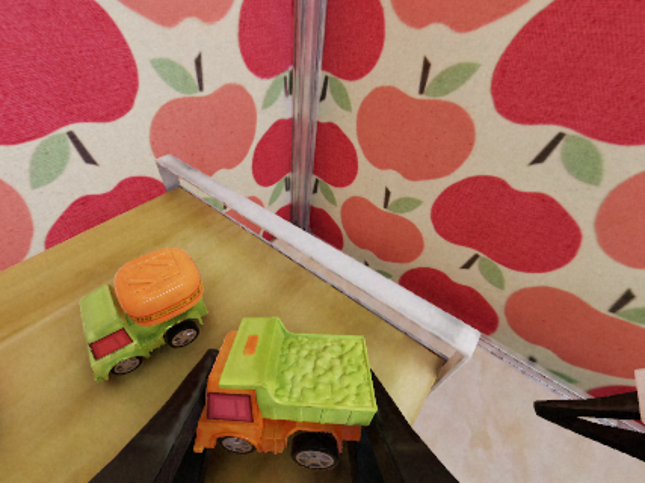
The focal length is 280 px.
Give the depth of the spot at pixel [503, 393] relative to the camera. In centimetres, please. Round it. It's 46 cm away.
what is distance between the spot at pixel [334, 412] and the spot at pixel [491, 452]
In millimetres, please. Best guess: 461 mm.
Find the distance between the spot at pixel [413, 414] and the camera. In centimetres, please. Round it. The camera is 11 cm from the spot at pixel [413, 414].
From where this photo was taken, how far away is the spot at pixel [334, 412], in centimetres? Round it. Close to 7 cm.
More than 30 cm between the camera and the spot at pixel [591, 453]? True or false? True
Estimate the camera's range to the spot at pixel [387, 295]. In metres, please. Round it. Maybe 0.12 m.
